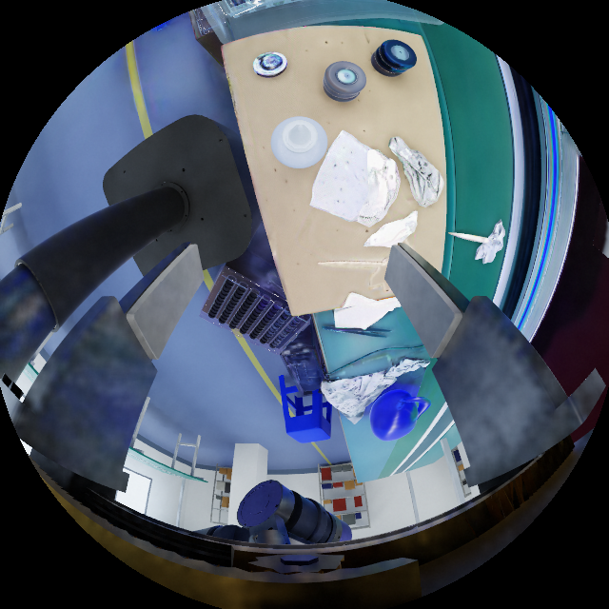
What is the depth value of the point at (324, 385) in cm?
~48.8 cm

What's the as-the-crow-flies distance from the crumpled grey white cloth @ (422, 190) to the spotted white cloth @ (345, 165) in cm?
~11.0 cm

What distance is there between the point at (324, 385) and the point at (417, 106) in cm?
~55.9 cm

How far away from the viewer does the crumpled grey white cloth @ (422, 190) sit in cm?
~23.3 cm

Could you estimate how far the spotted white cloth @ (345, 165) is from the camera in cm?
~22.3 cm

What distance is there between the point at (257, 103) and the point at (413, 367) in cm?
~58.6 cm

